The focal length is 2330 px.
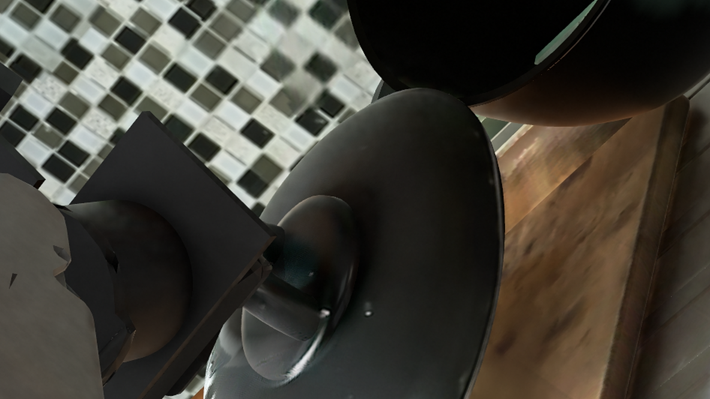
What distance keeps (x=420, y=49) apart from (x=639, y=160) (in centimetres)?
11.0

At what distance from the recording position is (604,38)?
0.910 metres

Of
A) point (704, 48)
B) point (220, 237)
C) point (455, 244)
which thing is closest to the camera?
point (220, 237)

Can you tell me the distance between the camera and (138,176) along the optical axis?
820 mm

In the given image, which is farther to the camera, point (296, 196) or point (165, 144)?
point (296, 196)

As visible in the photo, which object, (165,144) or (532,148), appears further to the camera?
(532,148)

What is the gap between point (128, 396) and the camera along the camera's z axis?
82.6 cm

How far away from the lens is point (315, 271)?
2.994ft

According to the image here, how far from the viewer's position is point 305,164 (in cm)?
98.2

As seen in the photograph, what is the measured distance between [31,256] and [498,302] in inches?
15.84

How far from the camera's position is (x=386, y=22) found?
1030 millimetres

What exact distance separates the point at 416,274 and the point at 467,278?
0.84 inches

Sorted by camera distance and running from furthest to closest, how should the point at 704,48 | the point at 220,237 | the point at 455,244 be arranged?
the point at 704,48
the point at 455,244
the point at 220,237

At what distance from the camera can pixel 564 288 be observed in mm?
977

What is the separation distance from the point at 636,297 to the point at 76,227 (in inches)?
10.13

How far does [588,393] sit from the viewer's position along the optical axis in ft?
2.896

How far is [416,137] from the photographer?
0.925m

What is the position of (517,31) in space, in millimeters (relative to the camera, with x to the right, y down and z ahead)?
(74, -76, 1058)

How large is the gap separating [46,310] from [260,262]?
198mm

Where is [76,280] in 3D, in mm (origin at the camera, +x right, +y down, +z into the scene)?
(-90, 26, 757)

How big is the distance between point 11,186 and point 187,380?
0.169m

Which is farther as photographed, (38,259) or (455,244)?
(455,244)

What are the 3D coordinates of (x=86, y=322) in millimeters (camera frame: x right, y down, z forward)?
(-75, 35, 656)
